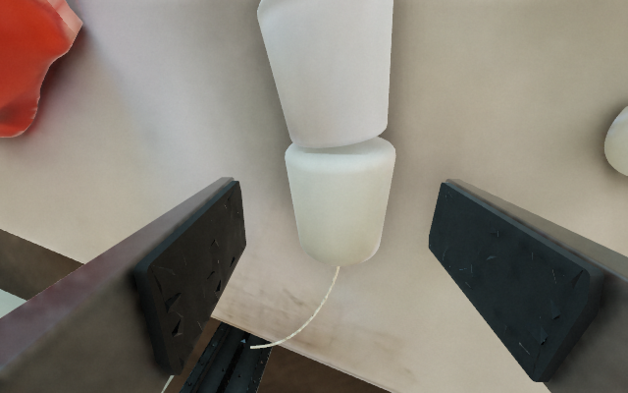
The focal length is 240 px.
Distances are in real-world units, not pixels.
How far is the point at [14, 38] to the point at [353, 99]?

About 5.2 in

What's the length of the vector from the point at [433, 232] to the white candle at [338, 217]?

About 1.2 in

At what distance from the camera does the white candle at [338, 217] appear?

About 3.0 in

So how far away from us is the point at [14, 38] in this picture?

About 3.5 in

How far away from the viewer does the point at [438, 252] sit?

About 2.9 in

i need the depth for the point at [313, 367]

About 56.9 in

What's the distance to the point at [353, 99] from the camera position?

About 2.5 in

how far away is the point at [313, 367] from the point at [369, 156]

About 68.3 in

